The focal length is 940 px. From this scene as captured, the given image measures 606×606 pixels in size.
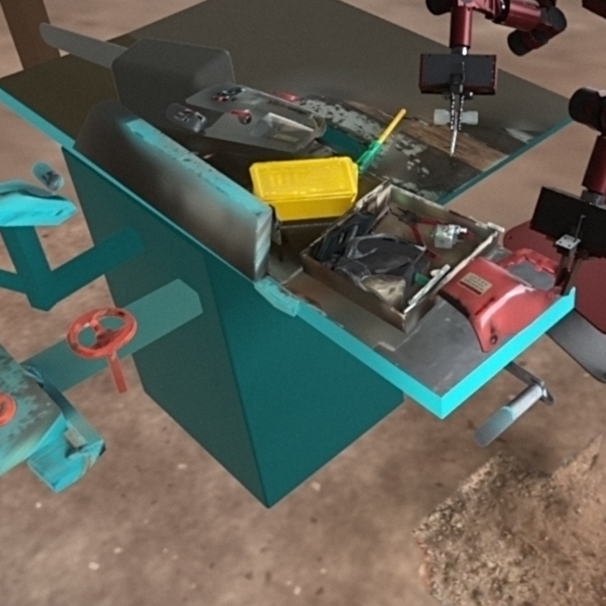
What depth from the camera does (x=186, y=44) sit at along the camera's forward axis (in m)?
2.091

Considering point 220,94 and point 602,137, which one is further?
point 220,94

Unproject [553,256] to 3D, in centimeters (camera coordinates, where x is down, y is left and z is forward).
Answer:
(-13.0, -71.1, 261.1)

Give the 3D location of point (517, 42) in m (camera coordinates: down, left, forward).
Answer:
(-0.625, -0.512, 2.175)

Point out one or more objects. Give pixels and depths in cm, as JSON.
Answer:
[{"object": "black coiled strap", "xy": [414, 248], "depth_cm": 164.3}, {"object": "red curved cover", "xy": [502, 291], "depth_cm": 140.6}]

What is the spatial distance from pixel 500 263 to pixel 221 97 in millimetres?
721

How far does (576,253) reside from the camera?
1.454m

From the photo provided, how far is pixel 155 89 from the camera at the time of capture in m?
2.047

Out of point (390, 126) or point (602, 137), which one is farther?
point (390, 126)

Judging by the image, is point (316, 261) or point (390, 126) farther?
point (390, 126)

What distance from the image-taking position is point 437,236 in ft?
5.511

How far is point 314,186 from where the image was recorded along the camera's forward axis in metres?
1.792

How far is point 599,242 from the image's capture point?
1.425 meters

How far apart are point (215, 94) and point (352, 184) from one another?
0.378 m

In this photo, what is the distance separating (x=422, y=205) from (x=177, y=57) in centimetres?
67.1

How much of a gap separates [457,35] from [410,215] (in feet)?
1.429

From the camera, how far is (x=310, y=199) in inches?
70.02

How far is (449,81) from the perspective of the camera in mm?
1907
